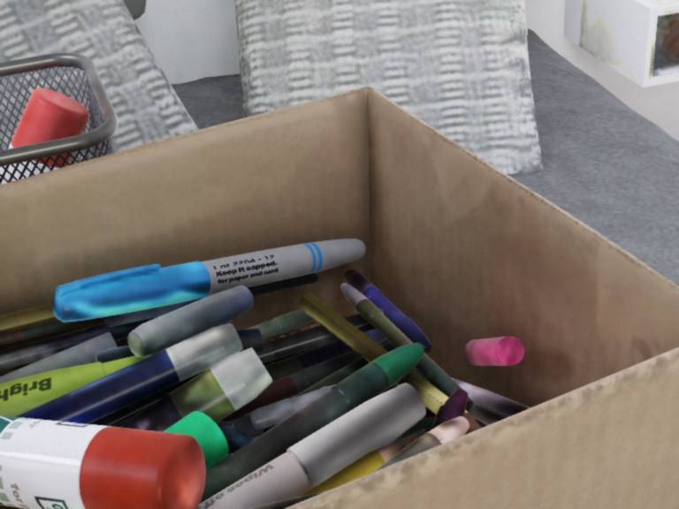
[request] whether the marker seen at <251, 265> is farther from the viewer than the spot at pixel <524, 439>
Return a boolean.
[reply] true
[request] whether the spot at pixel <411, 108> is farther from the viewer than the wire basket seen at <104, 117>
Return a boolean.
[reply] true
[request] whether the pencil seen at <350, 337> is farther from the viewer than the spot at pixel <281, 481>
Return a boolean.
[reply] true
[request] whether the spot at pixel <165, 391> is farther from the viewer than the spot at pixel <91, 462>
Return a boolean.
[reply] true
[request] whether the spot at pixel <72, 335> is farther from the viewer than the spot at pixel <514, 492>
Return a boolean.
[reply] true
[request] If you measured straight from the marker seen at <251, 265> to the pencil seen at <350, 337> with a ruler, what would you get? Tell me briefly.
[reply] Approximately 0.048 meters.
